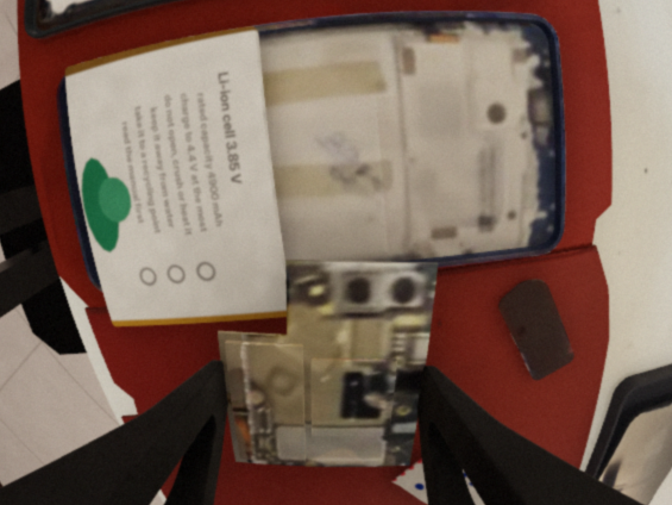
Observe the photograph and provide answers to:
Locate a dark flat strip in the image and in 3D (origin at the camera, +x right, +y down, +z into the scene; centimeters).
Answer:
[545,344], at (7.8, 3.6, 13.9)

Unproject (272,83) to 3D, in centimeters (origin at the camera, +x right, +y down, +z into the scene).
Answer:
(-1.8, -4.8, 11.0)

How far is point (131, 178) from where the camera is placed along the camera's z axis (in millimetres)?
110

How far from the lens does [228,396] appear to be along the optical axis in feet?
0.353

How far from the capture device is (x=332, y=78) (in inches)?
4.32

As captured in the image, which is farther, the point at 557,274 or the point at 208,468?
the point at 557,274

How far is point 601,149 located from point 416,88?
2.78 inches

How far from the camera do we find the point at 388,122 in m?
0.114

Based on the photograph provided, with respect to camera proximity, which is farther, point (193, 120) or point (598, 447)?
point (598, 447)

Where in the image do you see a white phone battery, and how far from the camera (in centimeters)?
[154,225], 11.5 centimeters

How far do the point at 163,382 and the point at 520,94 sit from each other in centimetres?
16.3

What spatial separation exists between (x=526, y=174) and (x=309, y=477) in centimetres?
14.9

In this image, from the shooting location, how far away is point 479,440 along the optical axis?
65 millimetres

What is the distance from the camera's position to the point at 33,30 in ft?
0.339

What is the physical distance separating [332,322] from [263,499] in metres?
0.125

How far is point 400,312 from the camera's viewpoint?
100mm

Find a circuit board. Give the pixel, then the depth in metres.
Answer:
(330, 390), 0.105 metres

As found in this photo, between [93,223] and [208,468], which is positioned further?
[93,223]

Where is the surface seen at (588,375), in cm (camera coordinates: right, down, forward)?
(10.7, 5.4, 14.8)

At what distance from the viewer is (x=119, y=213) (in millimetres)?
114
